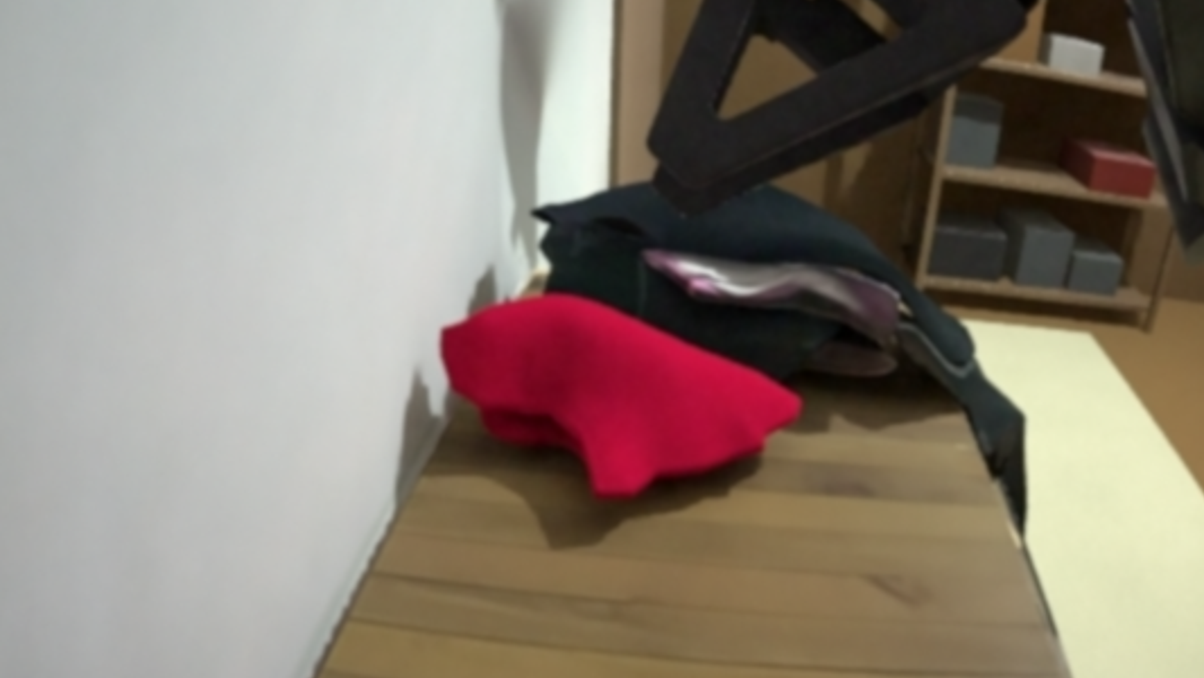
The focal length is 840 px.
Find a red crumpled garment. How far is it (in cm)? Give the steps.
Position in the image: (574, 355)
Endpoints: (440, 332), (731, 459)
Size in pixels = sqrt((731 - 440)**2 + (459 - 332)**2) = 318 px
Physical size ~ 26.5 cm
Depth = focal length * physical size / size in pixels = 840 * 26.5 / 318 = 70.0 cm
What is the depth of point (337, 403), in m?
0.547
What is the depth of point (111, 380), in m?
0.305
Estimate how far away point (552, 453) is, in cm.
70.8
